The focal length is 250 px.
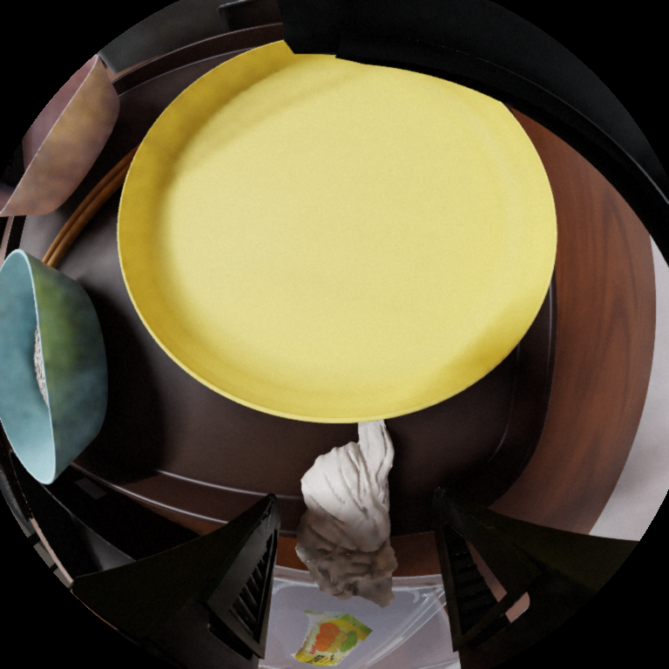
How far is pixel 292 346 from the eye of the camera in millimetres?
92

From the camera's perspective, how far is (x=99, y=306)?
0.094 metres

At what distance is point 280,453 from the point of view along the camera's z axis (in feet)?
0.317

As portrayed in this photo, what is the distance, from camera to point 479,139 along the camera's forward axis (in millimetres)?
86

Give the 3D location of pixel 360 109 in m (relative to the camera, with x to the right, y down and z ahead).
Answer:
(0.012, -0.108, 0.087)

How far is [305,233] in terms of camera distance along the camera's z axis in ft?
0.296

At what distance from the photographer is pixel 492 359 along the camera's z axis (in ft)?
0.240

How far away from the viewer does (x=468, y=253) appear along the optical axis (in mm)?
90

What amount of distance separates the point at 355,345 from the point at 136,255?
96 millimetres

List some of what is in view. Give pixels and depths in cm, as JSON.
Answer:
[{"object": "crumpled white tissue", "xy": [343, 533], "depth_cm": 7.0}, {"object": "yellow plate", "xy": [388, 251], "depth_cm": 9.0}, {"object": "light blue bowl", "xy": [62, 330], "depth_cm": 5.9}]

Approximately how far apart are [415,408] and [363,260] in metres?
0.055

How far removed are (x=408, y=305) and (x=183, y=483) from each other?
133 mm

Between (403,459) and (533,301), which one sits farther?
(403,459)

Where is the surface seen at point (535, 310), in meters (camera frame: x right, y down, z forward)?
(0.072, -0.009, 0.071)

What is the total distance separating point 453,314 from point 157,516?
19.4 cm

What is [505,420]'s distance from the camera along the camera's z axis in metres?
0.097
